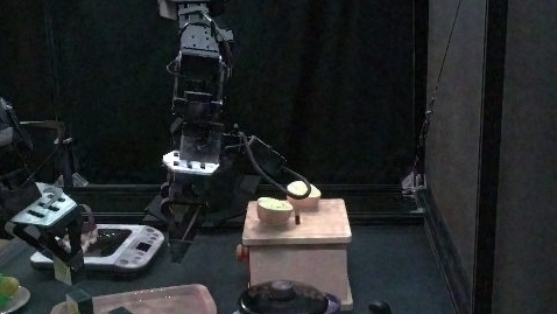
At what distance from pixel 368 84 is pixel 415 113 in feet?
0.362

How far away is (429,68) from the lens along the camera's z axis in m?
1.280

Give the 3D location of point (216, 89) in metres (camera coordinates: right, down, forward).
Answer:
(-0.134, -0.146, 1.406)

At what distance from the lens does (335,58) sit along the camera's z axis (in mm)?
1308

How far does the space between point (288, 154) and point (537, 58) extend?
82.9cm

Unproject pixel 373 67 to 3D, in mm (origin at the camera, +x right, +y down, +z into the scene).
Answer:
(191, -181, 1309)

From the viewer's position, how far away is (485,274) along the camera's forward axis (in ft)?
2.495

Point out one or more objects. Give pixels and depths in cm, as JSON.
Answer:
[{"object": "cookware", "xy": [258, 298], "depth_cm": 81.1}, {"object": "white toy appliance", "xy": [115, 248], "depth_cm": 106.3}]

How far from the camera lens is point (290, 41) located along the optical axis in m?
1.335

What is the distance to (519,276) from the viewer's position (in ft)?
2.190

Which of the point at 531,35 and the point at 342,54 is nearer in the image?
the point at 531,35

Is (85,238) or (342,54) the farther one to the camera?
(342,54)

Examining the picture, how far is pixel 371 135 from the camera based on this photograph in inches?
53.11

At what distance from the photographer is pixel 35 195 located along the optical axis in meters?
0.776

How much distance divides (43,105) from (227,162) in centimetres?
45.5

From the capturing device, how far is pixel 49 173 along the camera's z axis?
1.458 metres

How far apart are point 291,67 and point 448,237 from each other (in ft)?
1.543

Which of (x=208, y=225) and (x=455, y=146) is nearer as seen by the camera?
(x=455, y=146)
